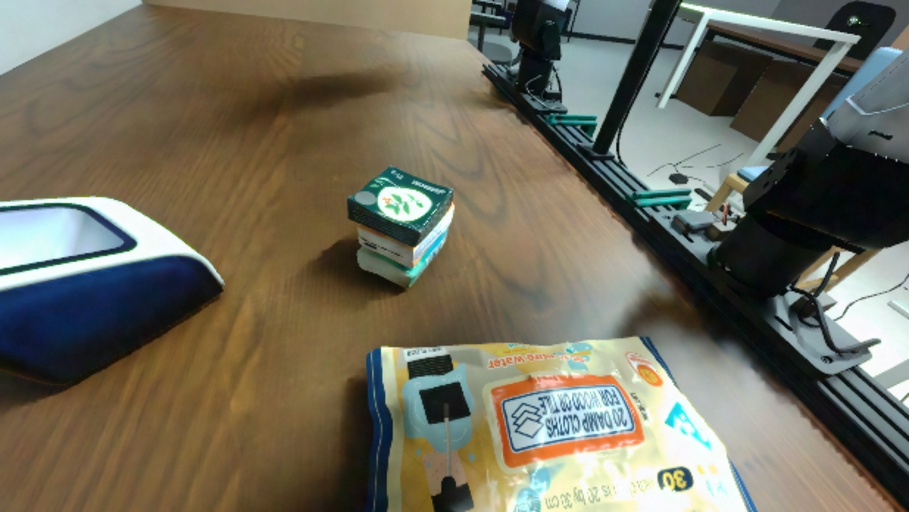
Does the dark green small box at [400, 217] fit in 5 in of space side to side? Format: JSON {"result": true}
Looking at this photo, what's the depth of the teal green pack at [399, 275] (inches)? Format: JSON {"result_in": 10.8}
